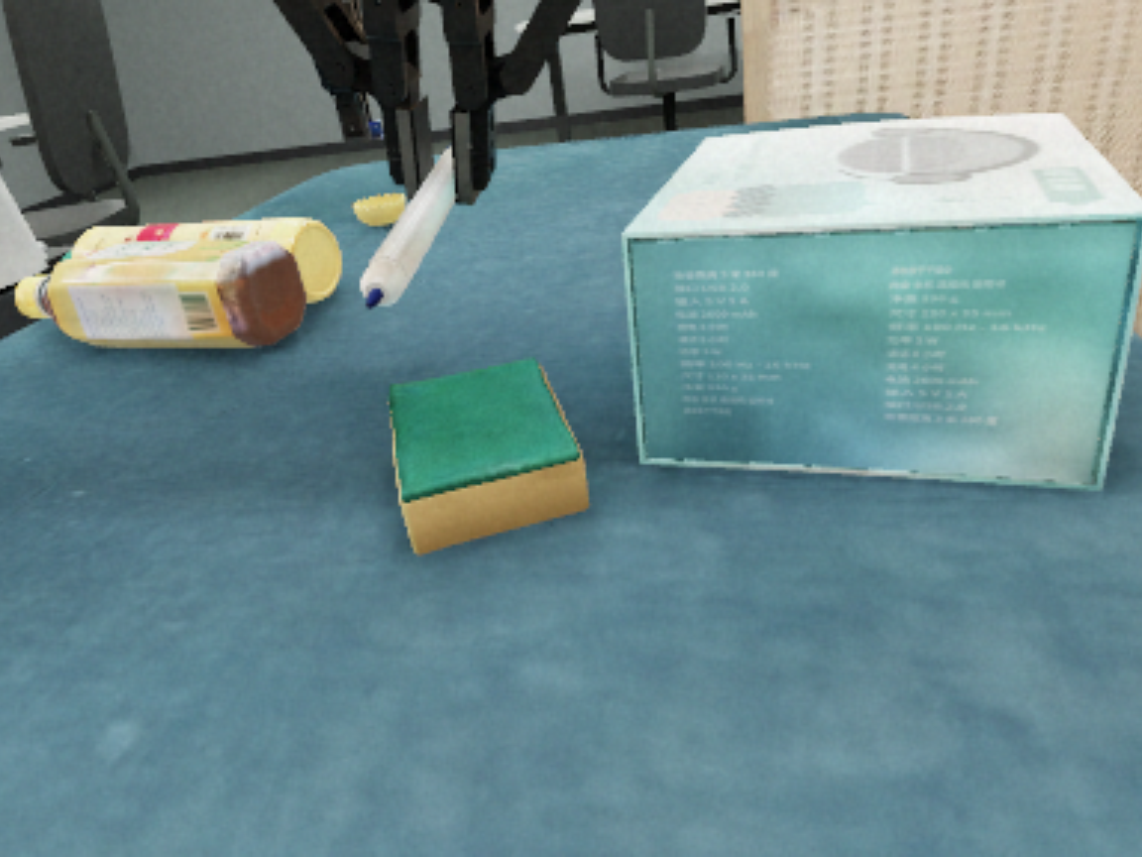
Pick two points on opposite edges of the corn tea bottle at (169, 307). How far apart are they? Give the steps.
Physical span ≈ 6.5 cm
Edge pixels: (169, 241), (169, 348)
Apparent span = 348 - 241 = 107 px
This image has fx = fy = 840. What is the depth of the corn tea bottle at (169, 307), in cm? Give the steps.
Distance = focal length · physical span / apparent span = 840 · 6.5 / 107 = 51.0 cm
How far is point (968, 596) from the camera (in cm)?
24.3
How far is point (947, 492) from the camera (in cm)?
28.9
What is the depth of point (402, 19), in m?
0.300
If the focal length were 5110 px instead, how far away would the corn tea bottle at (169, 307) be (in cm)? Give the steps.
Distance = focal length · physical span / apparent span = 5110 · 6.5 / 107 = 310.4 cm
